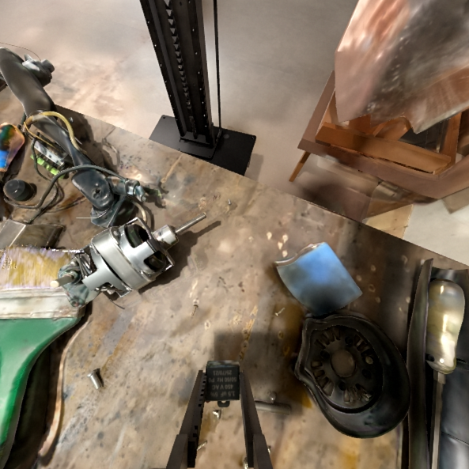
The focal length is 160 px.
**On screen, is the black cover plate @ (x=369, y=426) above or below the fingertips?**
Below.

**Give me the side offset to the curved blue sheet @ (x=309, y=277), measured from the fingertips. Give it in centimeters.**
Right 11.7 centimeters.

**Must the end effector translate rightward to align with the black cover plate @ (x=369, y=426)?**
Yes.

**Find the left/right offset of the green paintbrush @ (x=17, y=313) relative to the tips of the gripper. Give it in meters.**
Left 0.243 meters.

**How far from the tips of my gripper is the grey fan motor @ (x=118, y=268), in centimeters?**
14.4 centimeters.

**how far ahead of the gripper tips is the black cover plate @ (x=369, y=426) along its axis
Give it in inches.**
1.9 inches.

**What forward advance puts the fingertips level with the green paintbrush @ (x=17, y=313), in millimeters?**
48 millimeters.

